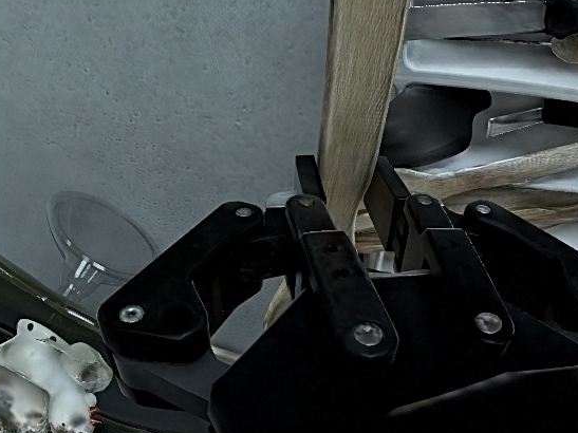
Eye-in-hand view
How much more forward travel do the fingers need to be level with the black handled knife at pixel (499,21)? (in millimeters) 114 mm
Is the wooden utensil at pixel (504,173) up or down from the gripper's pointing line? down
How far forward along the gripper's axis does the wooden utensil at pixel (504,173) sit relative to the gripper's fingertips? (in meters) 0.133 m
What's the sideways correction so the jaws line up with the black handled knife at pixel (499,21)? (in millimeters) right by 133 mm
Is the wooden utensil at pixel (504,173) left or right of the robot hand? right
